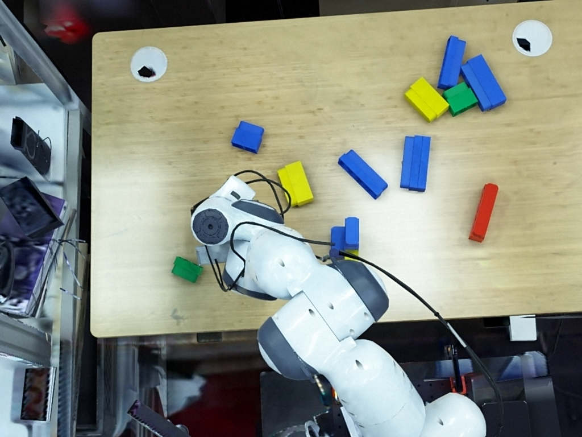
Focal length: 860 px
1. Is pixel (372, 297) nearer to the camera than the grommet cap at pixel (157, 67), or the other way round?
The grommet cap at pixel (157, 67) and pixel (372, 297) differ in depth, and the closer of them is pixel (372, 297).
2. Estimate how far the long blue building block at pixel (478, 77) lies from pixel (198, 231) in the physical scene. Report lengths in m.
A string stretched from pixel (198, 231) to the long blue building block at pixel (478, 77) would measure 0.82 m.
3. What's the depth to pixel (175, 299), in m?
Pixel (175, 299) sits 1.99 m from the camera.
4. The green building block at pixel (464, 96) or pixel (266, 329): which one is nearer the camera?
Of the green building block at pixel (464, 96) and pixel (266, 329), the camera is closer to pixel (266, 329).
5. Guess how far the long blue building block at pixel (478, 77) is from the lens. Report lengths in m.
The depth of the long blue building block at pixel (478, 77) is 2.04 m.
6. Compute the depth of the yellow building block at pixel (420, 89) in camera coordinates. Report lengths in m.
Along the camera's viewing axis, the yellow building block at pixel (420, 89) is 2.04 m out.
7. distance from the grommet cap at pixel (157, 67) to the green building block at pixel (464, 96), in m?
The green building block at pixel (464, 96) lies at a distance from the grommet cap at pixel (157, 67) of about 0.75 m.
